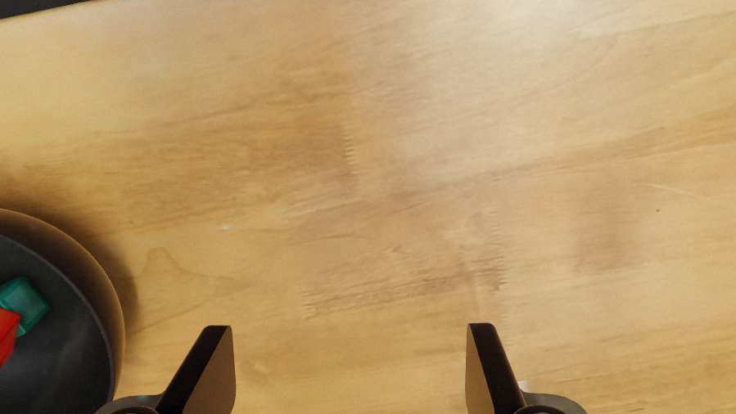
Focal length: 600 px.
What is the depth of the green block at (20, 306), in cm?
39.2
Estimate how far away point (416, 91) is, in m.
0.35
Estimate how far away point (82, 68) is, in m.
0.35
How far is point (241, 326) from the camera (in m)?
0.41
